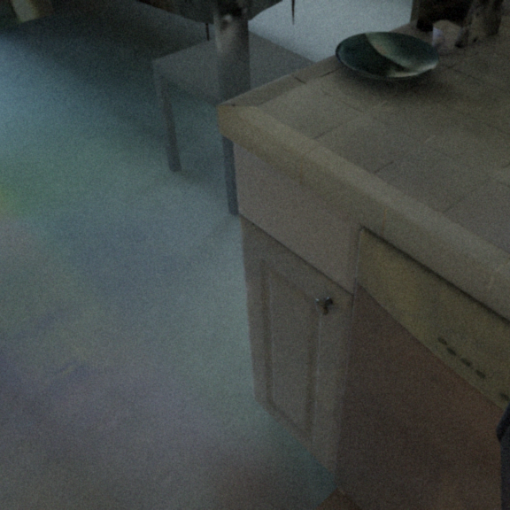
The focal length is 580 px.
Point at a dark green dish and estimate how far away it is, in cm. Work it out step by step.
Location: (383, 63)
Edges: (335, 56), (438, 56)
Apparent size = 438 − 335 = 103 px
True size ≈ 17.7 cm
Depth = focal length × true size / apparent size = 580 × 17.7 / 103 = 99.7 cm
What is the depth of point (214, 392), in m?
1.590
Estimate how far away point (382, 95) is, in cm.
94.3
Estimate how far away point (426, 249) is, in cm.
71.8
